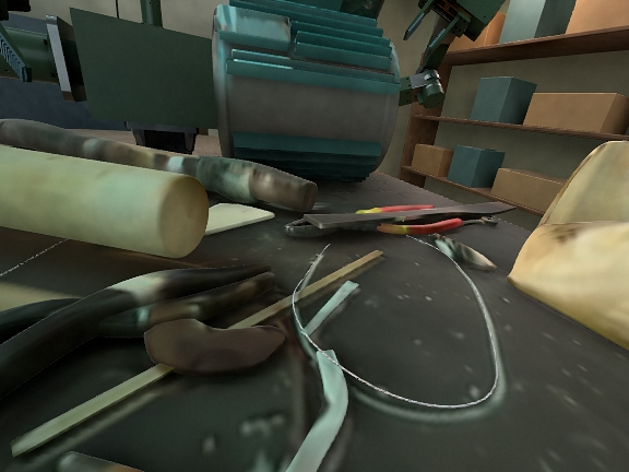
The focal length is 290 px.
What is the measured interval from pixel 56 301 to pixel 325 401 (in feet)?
0.365

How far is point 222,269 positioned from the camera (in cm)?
15.7

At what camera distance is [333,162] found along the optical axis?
13.91 inches

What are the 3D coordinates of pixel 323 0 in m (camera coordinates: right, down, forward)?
(0.013, -0.279, 0.344)

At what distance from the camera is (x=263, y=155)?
33.9 cm

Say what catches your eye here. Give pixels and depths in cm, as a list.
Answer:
- cream rod (64, 189): 15.2 cm
- thin wooden stick (153, 373): 10.9 cm
- flat metal bar (477, 211): 33.1 cm

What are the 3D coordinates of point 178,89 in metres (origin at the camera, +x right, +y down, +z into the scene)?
(-0.315, -0.348, 0.727)

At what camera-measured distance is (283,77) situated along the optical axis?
0.987 ft

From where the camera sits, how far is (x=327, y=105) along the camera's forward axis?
32.0 centimetres

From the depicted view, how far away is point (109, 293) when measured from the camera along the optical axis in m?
0.127

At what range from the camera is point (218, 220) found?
0.238 meters

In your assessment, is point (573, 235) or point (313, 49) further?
point (313, 49)

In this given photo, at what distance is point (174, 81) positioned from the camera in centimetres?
71.8

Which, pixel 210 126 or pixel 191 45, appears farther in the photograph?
pixel 210 126

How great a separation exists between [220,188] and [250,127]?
0.266 feet

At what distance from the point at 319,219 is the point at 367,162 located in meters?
0.173

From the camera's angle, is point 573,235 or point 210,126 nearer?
point 573,235

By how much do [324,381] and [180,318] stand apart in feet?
0.218
